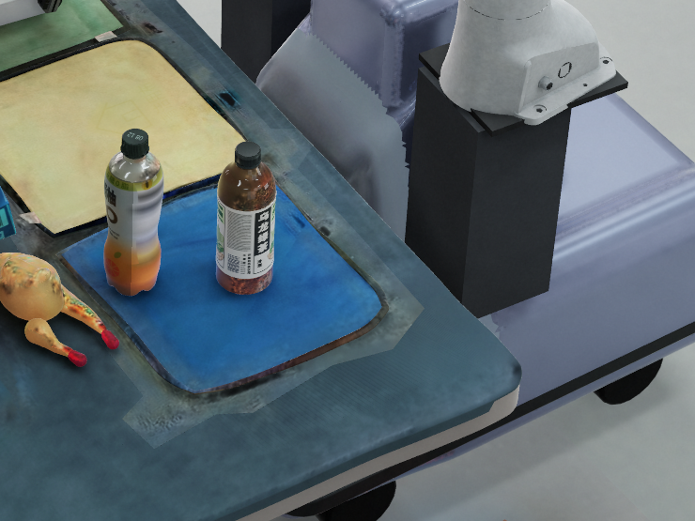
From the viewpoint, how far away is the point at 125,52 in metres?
3.646

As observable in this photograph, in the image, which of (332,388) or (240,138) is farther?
(240,138)

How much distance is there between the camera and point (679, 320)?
4122mm

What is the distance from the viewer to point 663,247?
13.099 ft

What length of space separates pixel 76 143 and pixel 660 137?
987mm

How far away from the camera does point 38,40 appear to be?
365.6 centimetres

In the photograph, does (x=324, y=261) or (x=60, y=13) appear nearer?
(x=324, y=261)

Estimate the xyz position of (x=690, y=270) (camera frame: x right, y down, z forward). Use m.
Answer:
(0.478, 0.014, 4.060)

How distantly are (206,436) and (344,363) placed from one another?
190mm

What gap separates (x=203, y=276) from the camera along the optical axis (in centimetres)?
335.6

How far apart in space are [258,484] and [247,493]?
0.057 feet

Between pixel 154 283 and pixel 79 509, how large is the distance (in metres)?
0.343

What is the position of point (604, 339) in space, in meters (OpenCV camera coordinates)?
(0.355, 0.109, 4.035)

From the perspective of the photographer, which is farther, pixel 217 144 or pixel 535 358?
pixel 535 358

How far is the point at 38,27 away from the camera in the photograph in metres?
3.675

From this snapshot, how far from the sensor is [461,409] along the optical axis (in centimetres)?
322.3

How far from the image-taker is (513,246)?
3.753 meters
